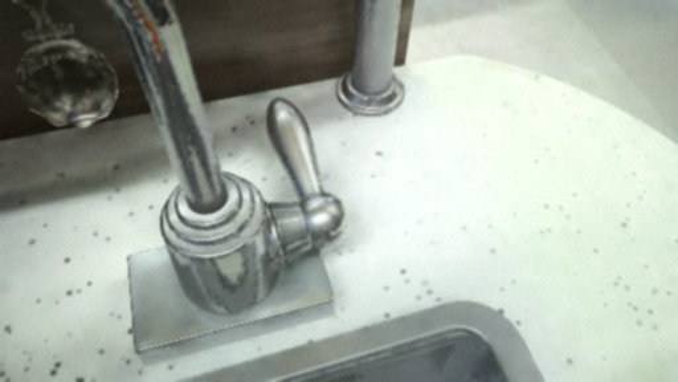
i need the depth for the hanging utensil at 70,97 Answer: I'd say 9.8 inches.
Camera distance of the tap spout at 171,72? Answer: Looks like 6.0 inches.
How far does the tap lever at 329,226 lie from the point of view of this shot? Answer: It's roughly 9.3 inches from the lens.
